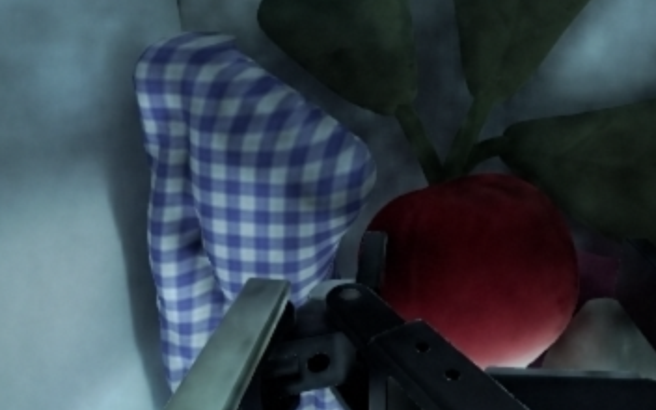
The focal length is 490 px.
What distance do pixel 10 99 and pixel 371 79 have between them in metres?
0.10

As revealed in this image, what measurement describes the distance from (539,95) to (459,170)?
5.3 cm

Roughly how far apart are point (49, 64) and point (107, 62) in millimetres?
23

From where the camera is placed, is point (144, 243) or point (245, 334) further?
point (144, 243)

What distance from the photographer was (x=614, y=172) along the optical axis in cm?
17.5

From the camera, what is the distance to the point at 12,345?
126mm

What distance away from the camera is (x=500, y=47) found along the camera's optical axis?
0.561 feet

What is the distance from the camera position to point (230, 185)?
0.14 m

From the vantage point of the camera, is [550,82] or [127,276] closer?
[127,276]

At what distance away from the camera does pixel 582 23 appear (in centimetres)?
18.1

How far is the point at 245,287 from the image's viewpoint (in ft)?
0.38

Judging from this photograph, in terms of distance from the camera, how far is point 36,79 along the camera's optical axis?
131 millimetres

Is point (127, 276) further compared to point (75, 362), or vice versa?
point (127, 276)

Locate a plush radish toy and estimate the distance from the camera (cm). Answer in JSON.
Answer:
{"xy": [474, 232], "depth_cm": 14.4}

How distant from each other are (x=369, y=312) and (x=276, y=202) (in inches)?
1.74

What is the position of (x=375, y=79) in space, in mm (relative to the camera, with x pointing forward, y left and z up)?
(169, -17, 43)

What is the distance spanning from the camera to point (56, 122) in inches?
5.44

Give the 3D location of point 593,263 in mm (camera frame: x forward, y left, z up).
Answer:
(185, -105, -23)
